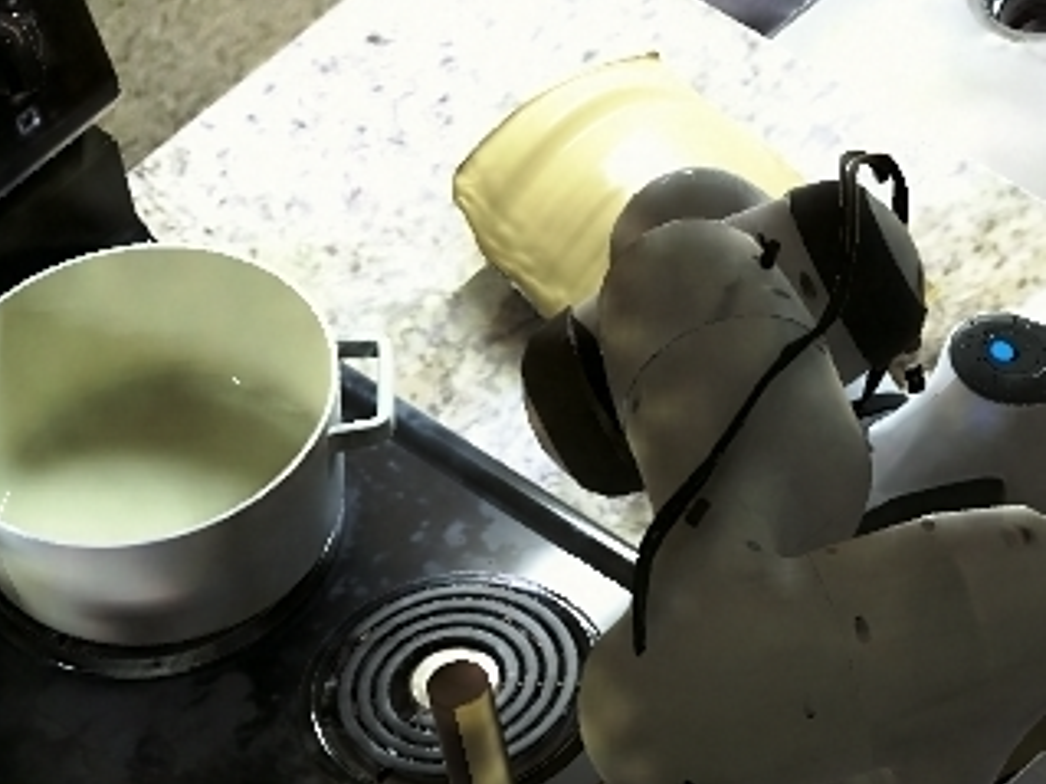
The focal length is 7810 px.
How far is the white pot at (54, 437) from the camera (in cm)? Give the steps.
Physical size ≈ 25.8 cm
Edge pixels: (10, 288), (307, 571)
Size in the image = sqrt((307 - 10)^2 + (571 - 288)^2) = 410 px
Depth = focal length * physical size / size in the image = 7810 * 25.8 / 410 = 491.5 cm
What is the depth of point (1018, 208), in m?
4.828
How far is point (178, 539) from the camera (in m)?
4.538
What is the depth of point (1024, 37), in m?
5.116
